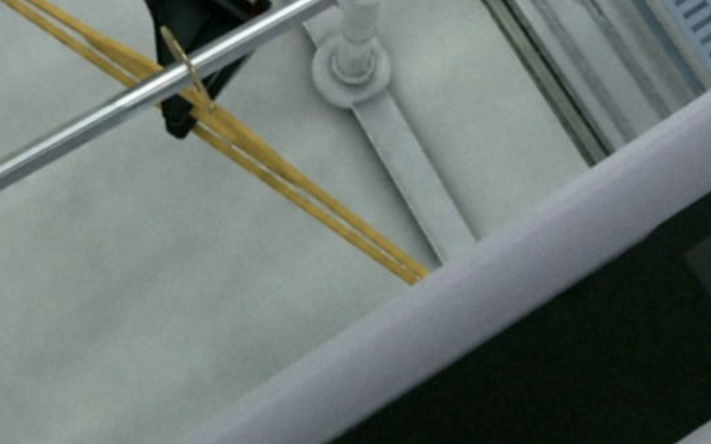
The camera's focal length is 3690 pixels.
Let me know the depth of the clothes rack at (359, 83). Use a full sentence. The camera sees the clothes rack at (359, 83) at a depth of 2.59 metres.
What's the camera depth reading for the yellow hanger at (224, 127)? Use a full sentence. From the look of it, the yellow hanger at (224, 127) is 2.26 metres from the camera.
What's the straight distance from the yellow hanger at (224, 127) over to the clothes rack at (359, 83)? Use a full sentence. The distance of the yellow hanger at (224, 127) from the clothes rack at (359, 83) is about 0.34 metres.
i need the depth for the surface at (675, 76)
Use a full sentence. Along the camera's viewing axis, the surface at (675, 76) is 2.62 metres out.
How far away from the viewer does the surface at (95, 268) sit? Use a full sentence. The camera sees the surface at (95, 268) at a depth of 2.58 metres.
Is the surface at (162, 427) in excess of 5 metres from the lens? no
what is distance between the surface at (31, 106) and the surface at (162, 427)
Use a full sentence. The surface at (162, 427) lies at a distance from the surface at (31, 106) of about 0.24 metres.
